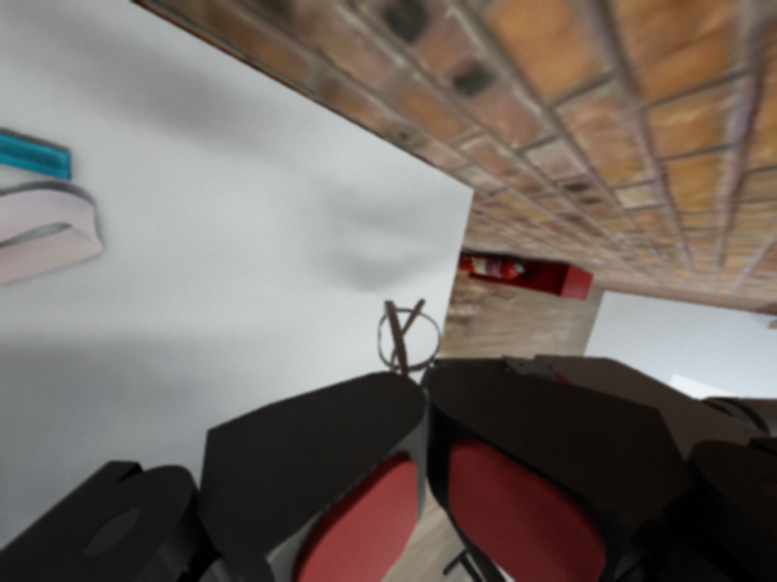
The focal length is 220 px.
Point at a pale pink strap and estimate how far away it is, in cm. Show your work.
Pixel: (37, 205)
Opposite edges: (35, 189), (52, 269)
Span in the image = √((52 − 35)² + (269 − 189)²) = 82 px
Actual span ≈ 6.4 cm
Distance from the camera = focal length × actual span ÷ span in the image = 220 × 6.4 ÷ 82 = 17.2 cm
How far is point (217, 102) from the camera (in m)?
0.223
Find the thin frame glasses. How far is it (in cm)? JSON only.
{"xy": [401, 340], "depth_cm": 13.1}
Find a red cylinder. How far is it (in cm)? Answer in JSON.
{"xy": [504, 265], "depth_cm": 138.0}
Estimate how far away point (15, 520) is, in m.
0.211
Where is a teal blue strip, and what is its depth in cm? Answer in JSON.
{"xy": [23, 155], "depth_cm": 16.7}
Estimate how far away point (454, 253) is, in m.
0.459
